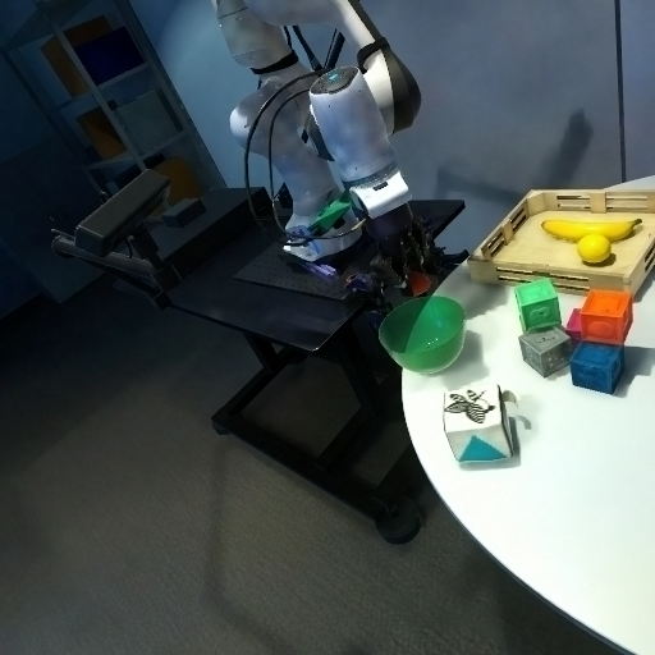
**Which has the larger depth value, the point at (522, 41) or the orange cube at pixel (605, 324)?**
The point at (522, 41)

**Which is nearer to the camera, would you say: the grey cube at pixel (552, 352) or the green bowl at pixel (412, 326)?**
The grey cube

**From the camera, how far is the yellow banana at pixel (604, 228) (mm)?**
923mm

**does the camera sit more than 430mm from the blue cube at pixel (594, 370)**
Yes

